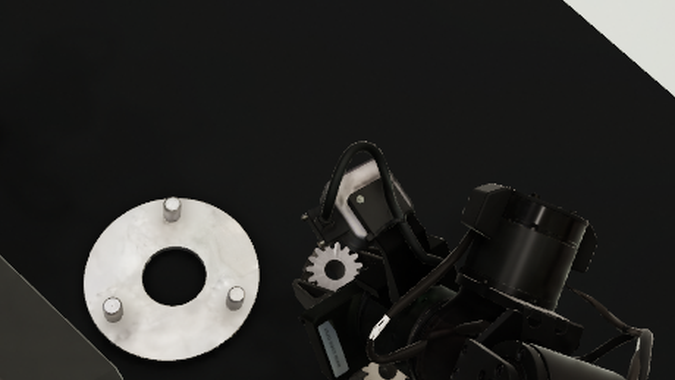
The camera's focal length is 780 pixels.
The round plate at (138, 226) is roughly 14 cm across.
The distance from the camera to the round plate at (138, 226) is 65 cm.
